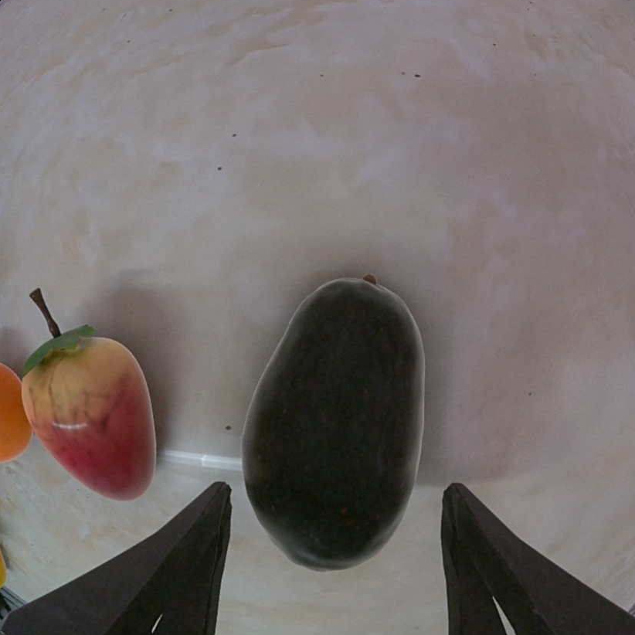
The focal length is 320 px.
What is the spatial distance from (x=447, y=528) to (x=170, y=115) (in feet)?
0.59

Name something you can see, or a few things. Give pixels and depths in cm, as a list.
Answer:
- dark avocado (317, 427): 6.3 cm
- orange fruit (8, 432): 8.8 cm
- red yellow strawberry (79, 378): 7.1 cm

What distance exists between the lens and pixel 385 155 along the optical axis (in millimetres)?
100

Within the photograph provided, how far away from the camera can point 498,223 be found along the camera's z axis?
0.10 m

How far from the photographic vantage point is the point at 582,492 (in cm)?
10.4

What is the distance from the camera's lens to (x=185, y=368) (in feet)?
0.35

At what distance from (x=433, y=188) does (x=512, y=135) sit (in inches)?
1.87

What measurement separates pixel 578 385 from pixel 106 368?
175 mm

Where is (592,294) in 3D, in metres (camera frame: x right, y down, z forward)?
(0.116, -0.012, 0.099)

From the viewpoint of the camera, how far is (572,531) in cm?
10.6

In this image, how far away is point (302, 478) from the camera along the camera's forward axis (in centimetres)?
6.1

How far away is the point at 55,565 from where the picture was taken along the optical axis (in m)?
0.12

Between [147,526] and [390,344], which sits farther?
[147,526]

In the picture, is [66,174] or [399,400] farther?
[66,174]

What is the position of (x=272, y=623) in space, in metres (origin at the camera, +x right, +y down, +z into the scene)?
(-0.026, 0.168, 0.116)

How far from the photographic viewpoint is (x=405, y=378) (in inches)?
2.72

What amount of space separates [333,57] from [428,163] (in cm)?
5.9

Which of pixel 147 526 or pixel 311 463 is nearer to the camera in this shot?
pixel 311 463
